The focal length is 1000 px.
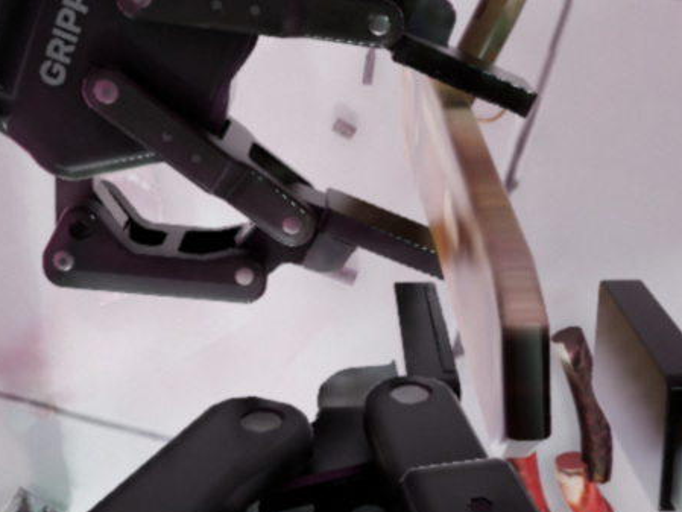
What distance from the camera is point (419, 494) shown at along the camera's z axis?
98 mm

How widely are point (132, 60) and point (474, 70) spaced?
85 mm

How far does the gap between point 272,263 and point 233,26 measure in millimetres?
65

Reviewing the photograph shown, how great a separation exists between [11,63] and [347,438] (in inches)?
6.36

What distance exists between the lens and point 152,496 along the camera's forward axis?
104 mm

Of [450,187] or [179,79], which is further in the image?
[179,79]

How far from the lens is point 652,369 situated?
13.9 centimetres

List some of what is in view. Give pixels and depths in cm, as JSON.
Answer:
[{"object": "brown handle plate", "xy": [451, 161], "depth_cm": 22.0}]

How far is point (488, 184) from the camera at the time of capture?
0.195 m

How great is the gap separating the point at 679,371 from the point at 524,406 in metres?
0.030

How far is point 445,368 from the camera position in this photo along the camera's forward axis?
0.135 metres

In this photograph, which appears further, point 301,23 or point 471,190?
point 301,23

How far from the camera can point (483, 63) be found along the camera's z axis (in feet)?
0.861

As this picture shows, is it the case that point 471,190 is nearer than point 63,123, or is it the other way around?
point 471,190

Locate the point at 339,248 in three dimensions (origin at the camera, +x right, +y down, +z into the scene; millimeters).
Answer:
(0, -2, 269)

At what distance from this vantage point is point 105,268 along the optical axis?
265 millimetres

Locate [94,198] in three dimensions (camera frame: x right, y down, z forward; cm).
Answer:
(-6.5, -1.5, 26.7)

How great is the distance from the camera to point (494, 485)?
0.322 feet
